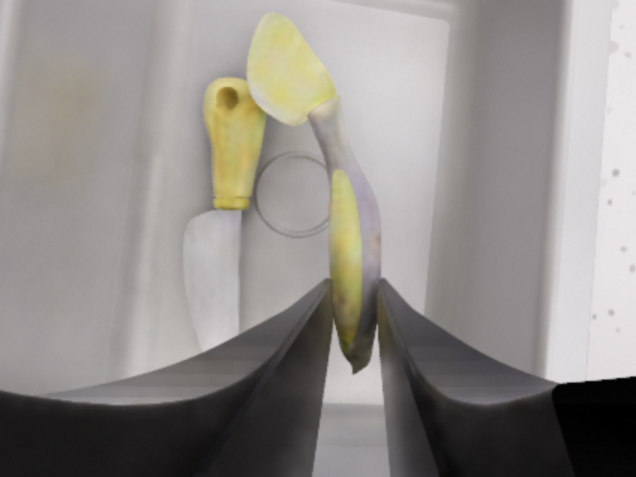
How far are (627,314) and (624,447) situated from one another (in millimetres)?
105

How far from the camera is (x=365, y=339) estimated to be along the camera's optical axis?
0.391 feet

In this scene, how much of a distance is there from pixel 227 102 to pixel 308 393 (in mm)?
130

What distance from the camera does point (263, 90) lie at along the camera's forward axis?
13.3 cm

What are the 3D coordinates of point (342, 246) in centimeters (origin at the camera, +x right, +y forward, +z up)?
(1.0, 12.1, -0.2)

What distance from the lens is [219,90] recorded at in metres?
0.158

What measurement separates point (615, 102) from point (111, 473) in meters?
0.147

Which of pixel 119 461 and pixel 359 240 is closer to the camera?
pixel 119 461

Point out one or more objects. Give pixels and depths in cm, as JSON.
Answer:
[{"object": "knife", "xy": [231, 179], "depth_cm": 15.9}, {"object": "yellow utensil", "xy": [279, 53], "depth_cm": 13.2}]

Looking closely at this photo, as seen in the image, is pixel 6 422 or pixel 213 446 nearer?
pixel 6 422

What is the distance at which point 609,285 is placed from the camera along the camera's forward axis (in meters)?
0.103

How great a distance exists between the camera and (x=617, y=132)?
0.102 m

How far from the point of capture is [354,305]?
0.392ft

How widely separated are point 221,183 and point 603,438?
0.498ft

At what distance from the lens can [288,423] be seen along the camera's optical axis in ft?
0.217

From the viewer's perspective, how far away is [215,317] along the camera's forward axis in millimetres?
169

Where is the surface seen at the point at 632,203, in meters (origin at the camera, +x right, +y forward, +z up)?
(0.103, 0.102, 0.012)

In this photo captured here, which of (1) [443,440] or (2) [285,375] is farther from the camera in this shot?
(2) [285,375]
